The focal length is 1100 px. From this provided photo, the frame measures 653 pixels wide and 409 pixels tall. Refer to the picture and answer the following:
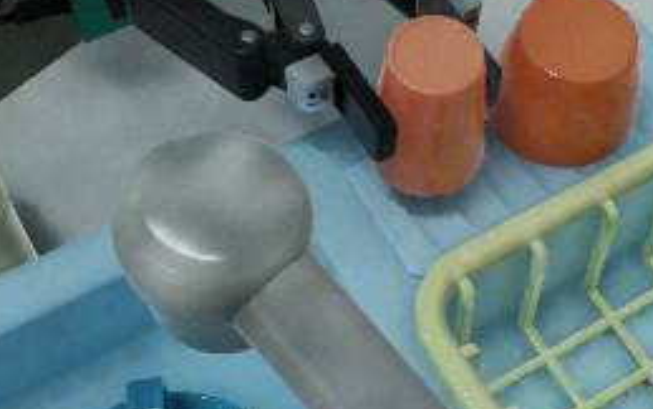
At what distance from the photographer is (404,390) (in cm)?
17.2

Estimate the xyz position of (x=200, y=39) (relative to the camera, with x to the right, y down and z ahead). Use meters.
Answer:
(-0.041, -0.054, 0.362)

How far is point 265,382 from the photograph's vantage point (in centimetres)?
42.2

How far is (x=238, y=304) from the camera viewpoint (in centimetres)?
17.1

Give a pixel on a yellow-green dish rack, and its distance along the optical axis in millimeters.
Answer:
[487, 251], 374 millimeters

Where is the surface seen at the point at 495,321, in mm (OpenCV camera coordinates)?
(67, 46, 429)

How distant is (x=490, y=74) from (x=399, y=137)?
0.119 feet

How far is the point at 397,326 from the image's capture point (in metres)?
0.37

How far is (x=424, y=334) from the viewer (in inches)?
14.17

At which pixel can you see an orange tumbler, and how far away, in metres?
(419, 61), 0.334 metres

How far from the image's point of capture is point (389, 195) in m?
0.39

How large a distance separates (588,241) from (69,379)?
20.1 cm

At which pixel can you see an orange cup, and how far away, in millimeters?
[563, 71], 366 millimeters

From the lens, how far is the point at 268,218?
170 millimetres

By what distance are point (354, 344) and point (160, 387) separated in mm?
219

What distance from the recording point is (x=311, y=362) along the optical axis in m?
0.17

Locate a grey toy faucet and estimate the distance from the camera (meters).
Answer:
[233, 195], 0.171 meters
